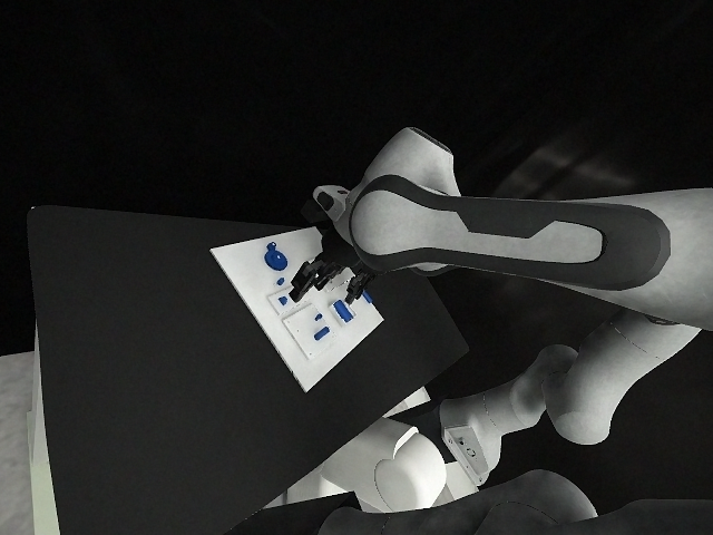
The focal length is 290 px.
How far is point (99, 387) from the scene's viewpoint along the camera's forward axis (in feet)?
1.37

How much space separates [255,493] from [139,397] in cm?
23.6

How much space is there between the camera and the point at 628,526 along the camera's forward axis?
0.25 m

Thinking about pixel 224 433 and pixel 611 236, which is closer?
pixel 611 236

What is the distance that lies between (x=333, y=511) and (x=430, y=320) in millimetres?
731

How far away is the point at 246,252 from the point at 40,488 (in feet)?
3.29

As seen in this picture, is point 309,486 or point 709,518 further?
point 309,486

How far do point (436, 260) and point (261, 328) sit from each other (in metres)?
0.49

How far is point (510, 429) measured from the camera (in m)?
0.75

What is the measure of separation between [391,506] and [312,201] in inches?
29.45

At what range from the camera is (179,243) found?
0.63 metres

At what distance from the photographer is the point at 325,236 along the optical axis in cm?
46.6

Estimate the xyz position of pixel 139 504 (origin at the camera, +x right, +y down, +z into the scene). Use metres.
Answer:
(-0.283, 0.310, 0.380)

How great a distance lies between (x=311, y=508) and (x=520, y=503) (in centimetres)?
45.4

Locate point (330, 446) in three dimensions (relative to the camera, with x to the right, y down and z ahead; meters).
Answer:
(-0.053, 0.363, 0.590)

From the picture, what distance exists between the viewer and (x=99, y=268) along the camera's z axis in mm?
503

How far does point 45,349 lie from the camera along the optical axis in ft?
1.33

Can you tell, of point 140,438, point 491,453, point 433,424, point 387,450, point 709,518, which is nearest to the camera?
point 709,518

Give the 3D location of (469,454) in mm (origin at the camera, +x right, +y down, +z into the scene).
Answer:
(312, 514, 801)

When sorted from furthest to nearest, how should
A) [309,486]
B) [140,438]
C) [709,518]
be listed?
[309,486], [140,438], [709,518]

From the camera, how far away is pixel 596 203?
20.8 centimetres

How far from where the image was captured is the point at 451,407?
853mm

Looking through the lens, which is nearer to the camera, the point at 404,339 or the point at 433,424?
the point at 433,424
